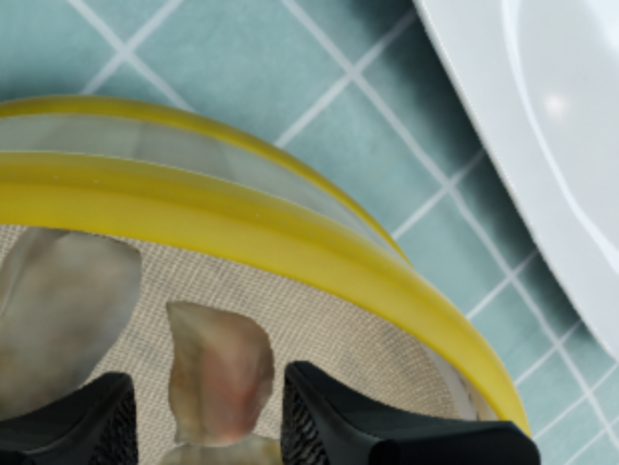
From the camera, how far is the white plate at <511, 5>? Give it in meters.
0.139 meters

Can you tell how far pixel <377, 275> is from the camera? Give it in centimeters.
8.3 centimeters

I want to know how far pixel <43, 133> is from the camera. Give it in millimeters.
93 millimeters

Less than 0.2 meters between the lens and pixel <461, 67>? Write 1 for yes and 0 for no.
1

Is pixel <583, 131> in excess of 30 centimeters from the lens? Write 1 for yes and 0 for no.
0

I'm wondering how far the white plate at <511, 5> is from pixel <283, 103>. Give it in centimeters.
7.5 centimeters

